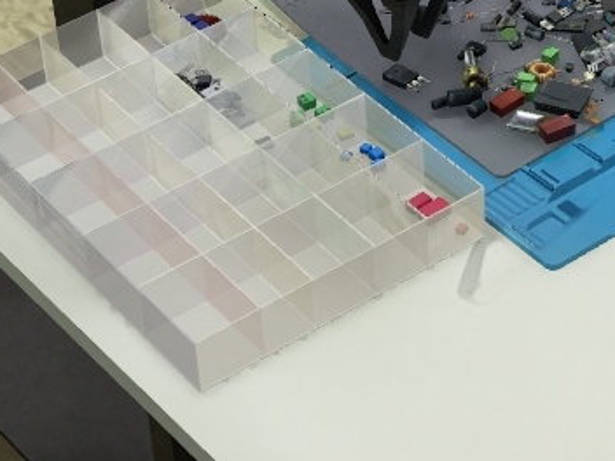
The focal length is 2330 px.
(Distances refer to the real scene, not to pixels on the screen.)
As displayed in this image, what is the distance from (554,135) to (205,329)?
29.1 centimetres

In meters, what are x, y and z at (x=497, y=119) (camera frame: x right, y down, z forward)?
(0.133, -0.078, 1.636)

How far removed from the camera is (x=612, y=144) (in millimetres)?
1614

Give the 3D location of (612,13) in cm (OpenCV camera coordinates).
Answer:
(22.5, -16.0, 171.8)

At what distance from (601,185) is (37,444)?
2.732 ft

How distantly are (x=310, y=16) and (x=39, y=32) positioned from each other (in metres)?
1.46

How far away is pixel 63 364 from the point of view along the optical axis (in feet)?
7.60

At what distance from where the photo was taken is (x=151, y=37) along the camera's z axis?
1.74 metres

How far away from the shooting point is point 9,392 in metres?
2.29

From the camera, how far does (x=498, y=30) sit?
1711 millimetres

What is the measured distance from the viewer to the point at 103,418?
2258 mm

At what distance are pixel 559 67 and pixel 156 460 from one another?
0.45 metres

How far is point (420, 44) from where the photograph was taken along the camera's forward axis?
170.6cm

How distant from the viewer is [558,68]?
1.68 meters

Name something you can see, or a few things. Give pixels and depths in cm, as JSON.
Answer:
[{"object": "clear compartment box", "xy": [201, 255], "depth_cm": 148.9}]
